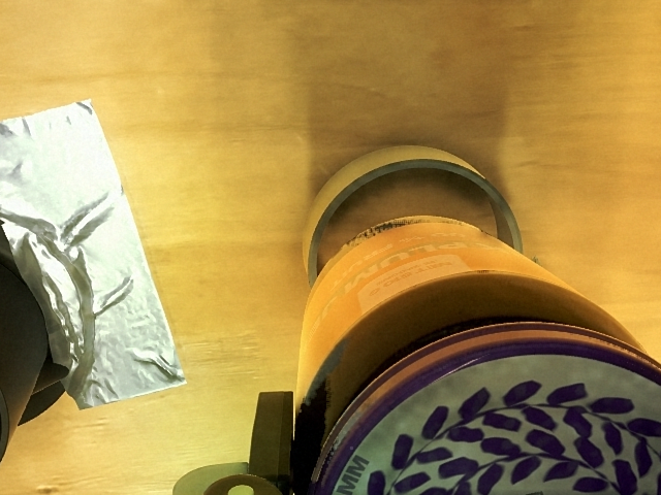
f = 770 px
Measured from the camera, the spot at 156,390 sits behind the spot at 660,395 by 22 centimetres.
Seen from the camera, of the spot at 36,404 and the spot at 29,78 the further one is the spot at 36,404.
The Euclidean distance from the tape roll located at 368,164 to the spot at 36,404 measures 17 centimetres.
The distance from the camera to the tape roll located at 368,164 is 29 centimetres.
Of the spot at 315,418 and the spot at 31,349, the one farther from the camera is the spot at 31,349.
